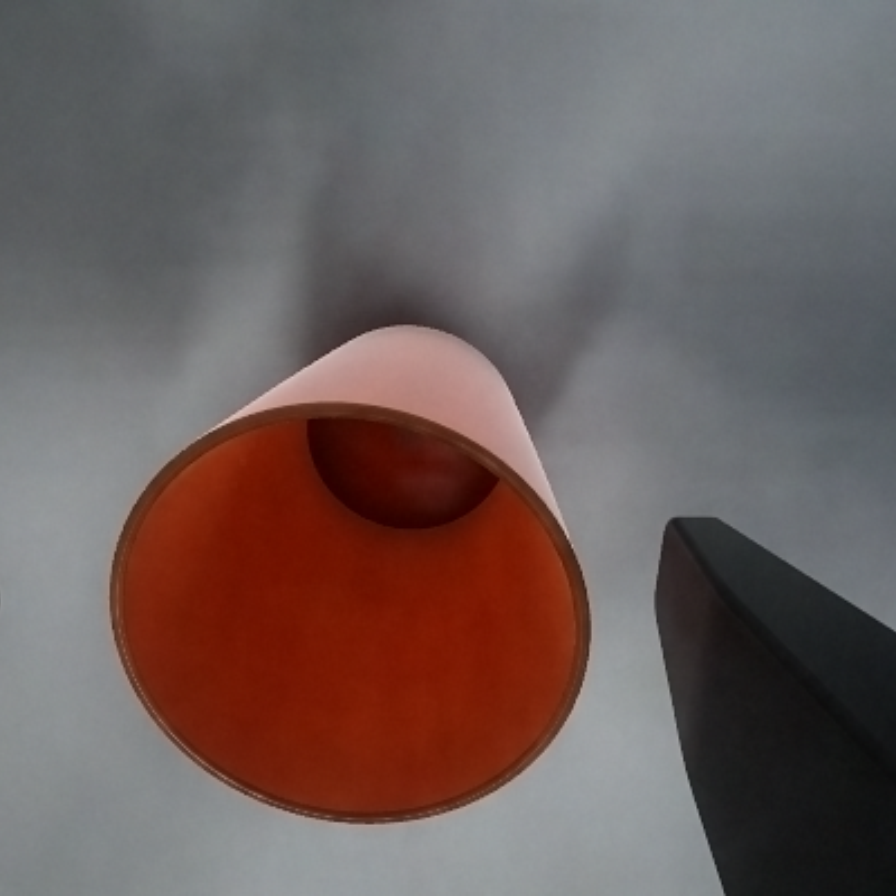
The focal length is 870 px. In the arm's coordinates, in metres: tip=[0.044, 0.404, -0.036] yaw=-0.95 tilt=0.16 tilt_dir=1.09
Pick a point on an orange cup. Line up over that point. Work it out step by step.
Orange cup: at (352, 514)
Spot straight below the gripper: (386, 415)
Gap right in the picture ≈ -0.005 m
Gap up in the picture ≈ -0.015 m
Picture right, in the arm's axes = (cos(yaw), sin(yaw)) = (cos(-0.95), sin(-0.95)) = (0.582, -0.813)
Picture up, in the arm's axes = (-sin(yaw), cos(yaw)) = (0.813, 0.582)
Move = gap right * picture right + gap up * picture up = -0.005 * (0.582, -0.813) + (-0.015) * (0.813, 0.582) = (-0.015, -0.005) m
Target = tip + move = (0.044, 0.404) + (-0.015, -0.005) = (0.029, 0.399) m
Distance to move = sqrt((-0.015)^2 + (-0.005)^2) = 0.016 m
Lined up to begin with (within 0.02 m)? 0.016 < 0.02, so yes
